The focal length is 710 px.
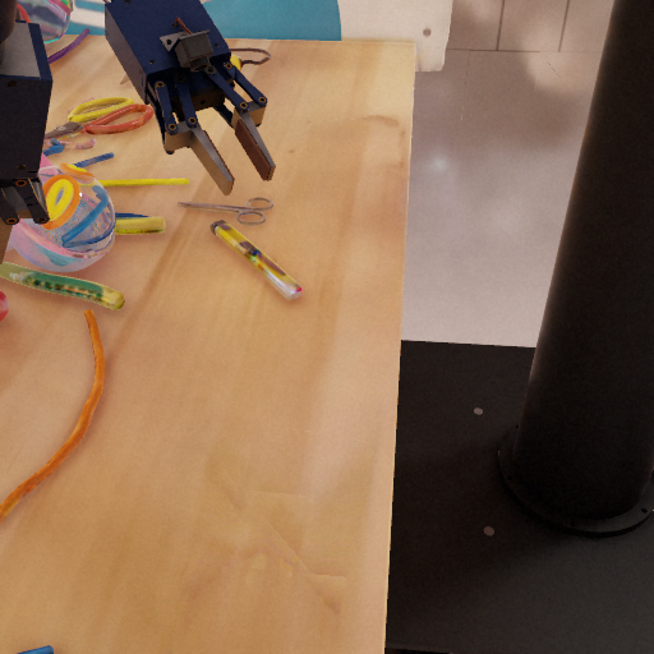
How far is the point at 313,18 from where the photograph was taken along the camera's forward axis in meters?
1.059

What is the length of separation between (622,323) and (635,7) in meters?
0.270

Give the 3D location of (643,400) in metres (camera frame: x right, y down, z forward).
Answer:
(0.313, 0.073, 0.706)

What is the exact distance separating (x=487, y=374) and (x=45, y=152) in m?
0.653

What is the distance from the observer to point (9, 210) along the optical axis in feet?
1.472

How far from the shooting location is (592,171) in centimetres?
61.8

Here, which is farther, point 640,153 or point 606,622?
point 606,622

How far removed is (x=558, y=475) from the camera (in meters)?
0.804

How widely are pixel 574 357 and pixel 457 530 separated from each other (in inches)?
10.10

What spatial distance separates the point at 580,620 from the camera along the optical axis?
742 mm

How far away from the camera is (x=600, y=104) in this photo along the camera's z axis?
591 mm

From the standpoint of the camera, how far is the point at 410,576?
2.572 feet

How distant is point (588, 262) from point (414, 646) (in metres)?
0.419

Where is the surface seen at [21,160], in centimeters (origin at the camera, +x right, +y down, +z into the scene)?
(-17.3, -9.4, 40.4)

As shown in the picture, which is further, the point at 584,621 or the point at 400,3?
the point at 400,3

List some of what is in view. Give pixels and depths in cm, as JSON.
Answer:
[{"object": "small steel scissors", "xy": [224, 208], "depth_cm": 66.3}, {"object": "long orange cord", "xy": [95, 335], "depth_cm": 51.1}, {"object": "large scissors", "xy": [96, 118], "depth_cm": 83.0}, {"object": "long yellow rod", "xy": [118, 182], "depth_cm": 70.4}]

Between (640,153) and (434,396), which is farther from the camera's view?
(434,396)

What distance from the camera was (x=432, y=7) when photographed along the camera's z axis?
1.032 m
